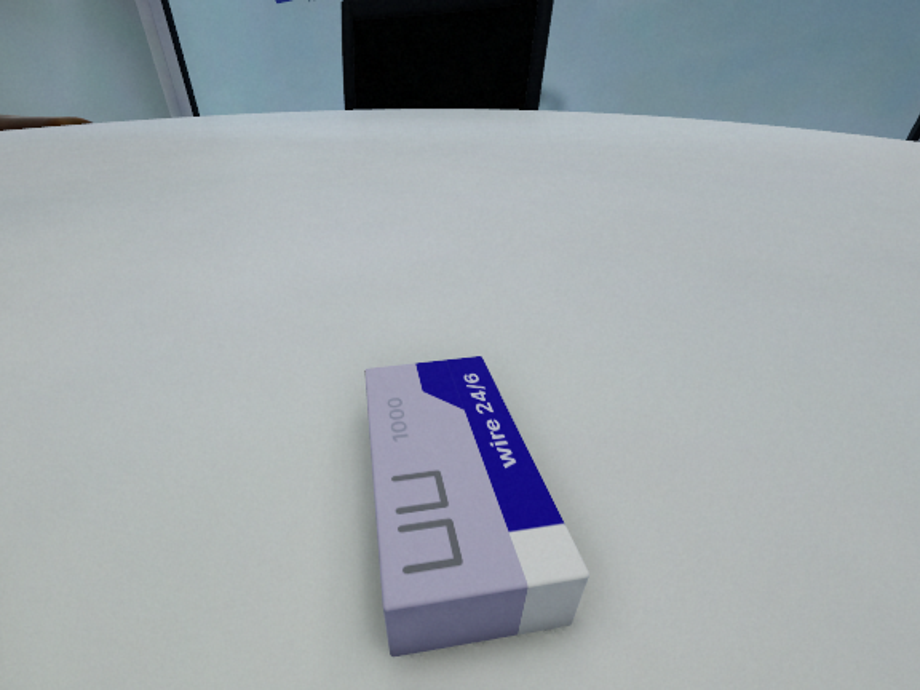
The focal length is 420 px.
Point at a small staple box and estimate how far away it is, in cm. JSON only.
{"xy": [457, 558], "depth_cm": 5.7}
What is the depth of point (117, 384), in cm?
11.6
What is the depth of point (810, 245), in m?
0.181
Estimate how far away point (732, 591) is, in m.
0.065
